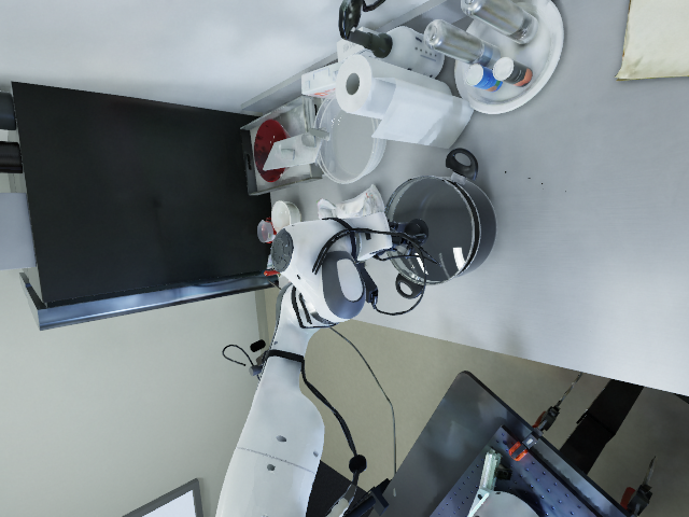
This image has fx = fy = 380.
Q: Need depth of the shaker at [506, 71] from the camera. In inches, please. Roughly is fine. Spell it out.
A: Twenty-nine inches.
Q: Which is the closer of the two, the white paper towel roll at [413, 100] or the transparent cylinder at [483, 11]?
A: The transparent cylinder.
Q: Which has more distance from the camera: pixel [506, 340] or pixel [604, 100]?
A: Pixel [506, 340].
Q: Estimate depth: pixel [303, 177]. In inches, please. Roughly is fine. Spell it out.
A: Fifty-two inches.
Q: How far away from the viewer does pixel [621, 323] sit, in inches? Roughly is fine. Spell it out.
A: Twenty-nine inches.
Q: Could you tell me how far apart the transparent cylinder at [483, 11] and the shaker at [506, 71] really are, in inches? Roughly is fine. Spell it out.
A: Five inches.
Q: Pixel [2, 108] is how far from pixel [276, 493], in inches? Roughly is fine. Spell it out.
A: Fifty-one inches.
